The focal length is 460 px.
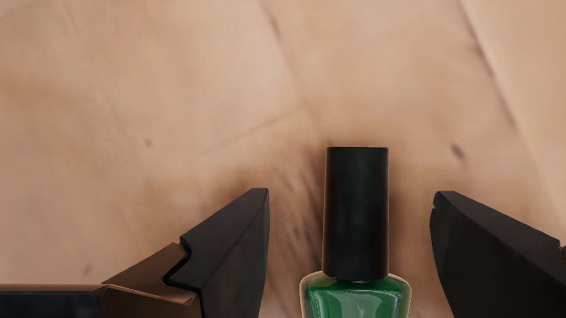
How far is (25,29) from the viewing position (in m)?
0.124

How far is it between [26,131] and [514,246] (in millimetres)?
121

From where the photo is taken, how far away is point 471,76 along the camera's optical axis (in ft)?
0.385

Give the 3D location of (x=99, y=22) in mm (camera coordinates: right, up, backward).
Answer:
(-49, 36, -123)

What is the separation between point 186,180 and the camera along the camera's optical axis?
12.3 centimetres

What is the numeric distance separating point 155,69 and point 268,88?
0.031m

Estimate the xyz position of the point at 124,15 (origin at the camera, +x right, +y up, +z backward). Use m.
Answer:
(-0.042, 0.038, -0.122)

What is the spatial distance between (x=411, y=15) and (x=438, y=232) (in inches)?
2.20

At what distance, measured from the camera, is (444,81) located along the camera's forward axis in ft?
0.387

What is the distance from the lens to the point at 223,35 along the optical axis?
0.397 feet

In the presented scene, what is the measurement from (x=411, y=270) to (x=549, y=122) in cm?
5.2

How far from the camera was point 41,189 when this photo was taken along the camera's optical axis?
12.6 cm

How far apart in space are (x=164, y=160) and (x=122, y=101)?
0.019 meters

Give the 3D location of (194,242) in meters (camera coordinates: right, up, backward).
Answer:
(-0.014, -0.014, -0.075)

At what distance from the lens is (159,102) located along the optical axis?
0.123 m

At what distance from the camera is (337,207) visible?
106 millimetres

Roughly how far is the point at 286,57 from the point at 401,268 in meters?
0.063

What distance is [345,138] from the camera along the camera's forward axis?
0.120m
